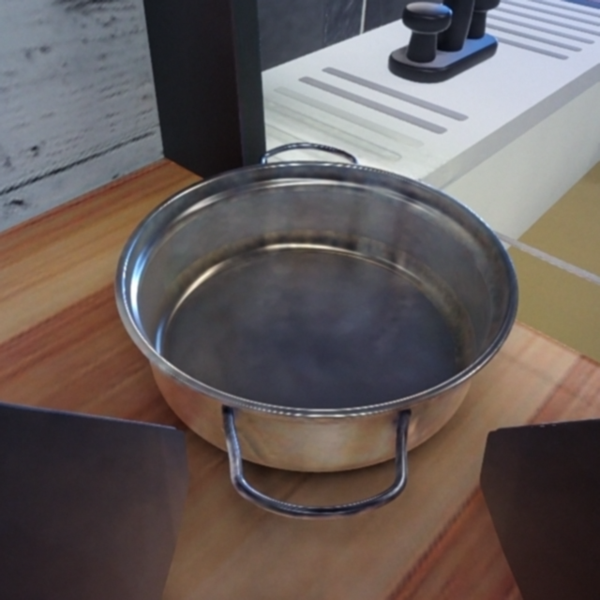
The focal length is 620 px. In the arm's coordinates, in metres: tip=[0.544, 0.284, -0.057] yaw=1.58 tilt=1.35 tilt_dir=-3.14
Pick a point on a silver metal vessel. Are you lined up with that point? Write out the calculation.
Silver metal vessel: at (328, 345)
Going straight down, the gripper lands at: (325, 549)
Error right in the picture ≈ 0.004 m
Error up in the picture ≈ 0.057 m
Picture right, in the arm's axes = (cos(yaw), sin(yaw)) = (cos(1.58), sin(1.58)) = (-0.009, 1.000)
Picture up, in the arm's axes = (-sin(yaw), cos(yaw)) = (-1.000, -0.009)
Move = error right * picture right + error up * picture up = 0.004 * (-0.009, 1.000) + 0.057 * (-1.000, -0.009) = (-0.057, 0.003) m
Target = tip + move = (0.544, 0.284) + (-0.057, 0.003) = (0.487, 0.287) m
Distance to move = sqrt((-0.057)^2 + 0.003^2) = 0.057 m
Lined up (within 0.02 m)? 0.057 >= 0.02, so no
